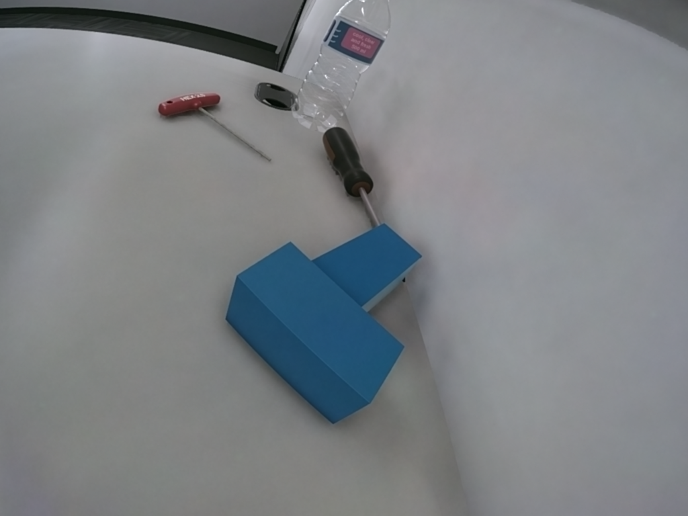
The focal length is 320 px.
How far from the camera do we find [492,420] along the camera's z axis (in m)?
0.15

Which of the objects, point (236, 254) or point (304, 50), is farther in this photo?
point (304, 50)

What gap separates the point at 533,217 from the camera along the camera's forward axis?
155 mm

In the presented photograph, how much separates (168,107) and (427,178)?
0.818 feet

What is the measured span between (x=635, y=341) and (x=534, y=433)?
0.226ft

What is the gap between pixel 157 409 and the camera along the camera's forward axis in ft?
0.38

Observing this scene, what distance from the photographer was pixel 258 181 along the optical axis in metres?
0.26

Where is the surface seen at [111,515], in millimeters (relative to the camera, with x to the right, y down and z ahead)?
(-94, 105, 73)

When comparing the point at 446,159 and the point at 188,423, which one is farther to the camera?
the point at 446,159

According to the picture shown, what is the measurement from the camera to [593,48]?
116 mm

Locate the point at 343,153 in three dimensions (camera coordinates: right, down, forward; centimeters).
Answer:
(0.0, -10.3, 30.1)

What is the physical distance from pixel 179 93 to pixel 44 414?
0.34 m

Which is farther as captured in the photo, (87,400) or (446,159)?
(446,159)

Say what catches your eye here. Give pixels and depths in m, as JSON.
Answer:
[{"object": "clear water bottle", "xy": [359, 29], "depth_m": 0.272}, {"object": "blue block", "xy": [302, 341], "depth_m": 0.130}]

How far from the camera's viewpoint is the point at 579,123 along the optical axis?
0.426 ft

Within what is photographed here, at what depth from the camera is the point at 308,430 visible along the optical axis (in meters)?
0.14

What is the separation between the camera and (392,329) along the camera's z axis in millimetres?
215

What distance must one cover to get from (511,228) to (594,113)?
8.5 cm
